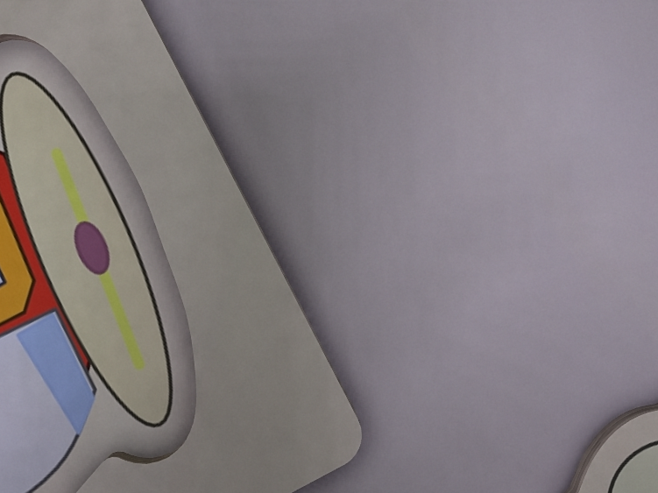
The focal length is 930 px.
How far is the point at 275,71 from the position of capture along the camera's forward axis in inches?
4.56

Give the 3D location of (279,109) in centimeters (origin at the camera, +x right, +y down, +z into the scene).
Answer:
(-0.6, -1.7, 11.6)

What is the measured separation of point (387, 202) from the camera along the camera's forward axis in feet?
0.381

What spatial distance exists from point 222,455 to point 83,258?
0.096 ft

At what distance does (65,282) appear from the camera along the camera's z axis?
0.113 m

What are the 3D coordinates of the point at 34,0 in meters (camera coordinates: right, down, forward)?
(-0.035, -0.029, 0.110)

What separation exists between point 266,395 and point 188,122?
3.4cm

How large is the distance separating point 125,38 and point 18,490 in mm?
56

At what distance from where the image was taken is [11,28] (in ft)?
0.359

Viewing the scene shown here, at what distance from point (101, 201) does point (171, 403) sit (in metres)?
0.026

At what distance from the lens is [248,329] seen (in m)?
0.110

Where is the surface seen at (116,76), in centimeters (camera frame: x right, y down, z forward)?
(-2.5, -2.0, 11.0)

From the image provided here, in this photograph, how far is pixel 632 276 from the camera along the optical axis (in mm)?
117

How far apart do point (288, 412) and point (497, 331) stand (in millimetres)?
28

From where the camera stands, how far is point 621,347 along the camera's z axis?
0.382ft

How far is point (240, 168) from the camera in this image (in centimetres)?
11.6

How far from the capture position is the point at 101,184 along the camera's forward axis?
0.113 metres
